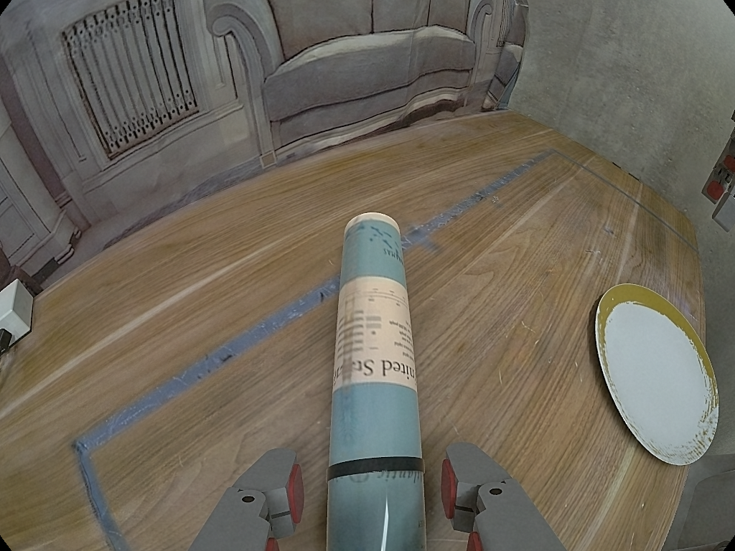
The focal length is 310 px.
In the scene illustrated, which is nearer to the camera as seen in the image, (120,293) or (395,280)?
(395,280)

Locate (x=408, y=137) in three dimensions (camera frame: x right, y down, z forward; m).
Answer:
(0.085, -0.288, 0.600)

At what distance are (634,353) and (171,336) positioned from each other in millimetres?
522

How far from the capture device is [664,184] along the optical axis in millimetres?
592

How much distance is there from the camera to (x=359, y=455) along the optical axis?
0.161 m

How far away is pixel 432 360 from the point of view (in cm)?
27.0

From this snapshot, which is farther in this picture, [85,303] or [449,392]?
[85,303]

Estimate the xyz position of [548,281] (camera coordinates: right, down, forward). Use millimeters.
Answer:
(227, 8, 345)

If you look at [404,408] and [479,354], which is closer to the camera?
[404,408]

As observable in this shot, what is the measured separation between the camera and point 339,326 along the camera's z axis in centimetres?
24.0

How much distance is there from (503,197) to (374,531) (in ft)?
1.589

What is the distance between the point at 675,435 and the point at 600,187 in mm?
565

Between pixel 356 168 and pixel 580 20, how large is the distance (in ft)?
2.833

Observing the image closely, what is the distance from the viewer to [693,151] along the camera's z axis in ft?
1.532

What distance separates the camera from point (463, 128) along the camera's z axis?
0.678 metres

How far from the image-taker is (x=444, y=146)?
1.912ft

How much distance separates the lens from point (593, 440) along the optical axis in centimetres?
21.0
